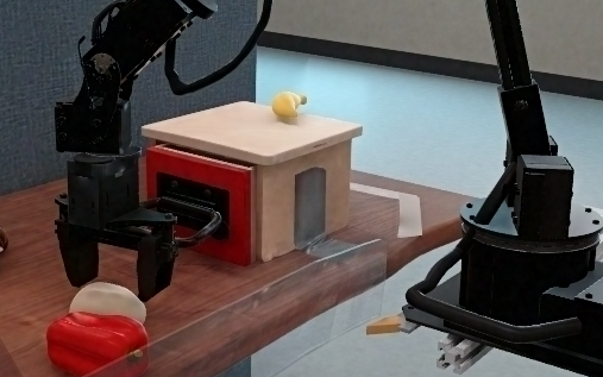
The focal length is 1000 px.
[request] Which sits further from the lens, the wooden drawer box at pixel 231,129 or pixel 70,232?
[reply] The wooden drawer box at pixel 231,129 is farther.
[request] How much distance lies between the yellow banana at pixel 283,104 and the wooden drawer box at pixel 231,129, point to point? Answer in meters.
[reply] About 0.060 m apart.
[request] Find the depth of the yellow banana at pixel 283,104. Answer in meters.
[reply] Roughly 0.953 m.
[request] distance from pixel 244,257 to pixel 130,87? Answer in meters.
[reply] 0.216 m
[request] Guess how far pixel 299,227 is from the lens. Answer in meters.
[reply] Its depth is about 0.916 m.
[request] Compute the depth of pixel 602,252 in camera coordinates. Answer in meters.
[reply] 0.911 m, roughly.
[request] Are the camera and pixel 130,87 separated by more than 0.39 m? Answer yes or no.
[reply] yes
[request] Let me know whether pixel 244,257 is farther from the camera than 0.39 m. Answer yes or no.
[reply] yes
